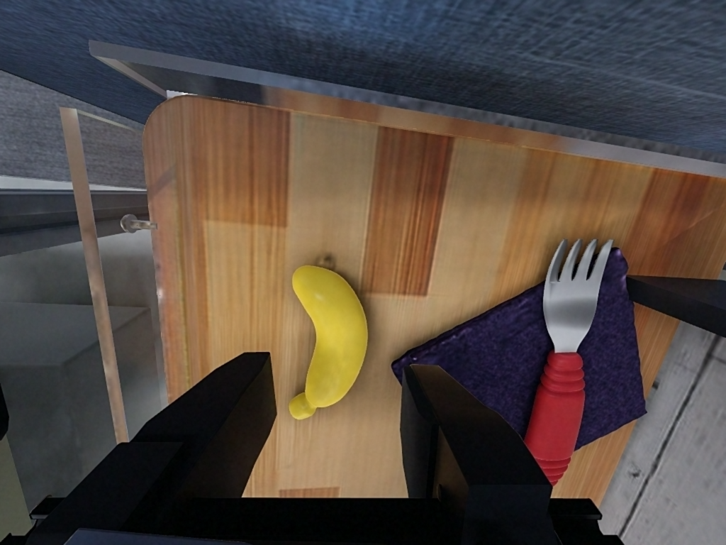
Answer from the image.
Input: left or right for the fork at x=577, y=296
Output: Right
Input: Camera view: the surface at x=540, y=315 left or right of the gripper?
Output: Right
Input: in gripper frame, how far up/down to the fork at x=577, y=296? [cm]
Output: 1.5 cm up
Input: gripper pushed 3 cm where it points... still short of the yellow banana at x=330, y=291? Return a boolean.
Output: False
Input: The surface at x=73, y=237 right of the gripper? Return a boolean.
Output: False
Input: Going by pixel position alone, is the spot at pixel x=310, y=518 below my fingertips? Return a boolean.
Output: True
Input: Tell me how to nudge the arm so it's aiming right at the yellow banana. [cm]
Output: 0.4 cm to the left, 2.5 cm up
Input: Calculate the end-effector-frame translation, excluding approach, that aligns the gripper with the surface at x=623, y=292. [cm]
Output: 13.1 cm to the right, 1.4 cm up
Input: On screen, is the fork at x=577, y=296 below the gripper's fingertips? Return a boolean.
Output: False
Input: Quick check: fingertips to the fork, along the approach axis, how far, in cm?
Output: 3.8 cm
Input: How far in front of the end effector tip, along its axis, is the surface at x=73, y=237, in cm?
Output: 15.1 cm
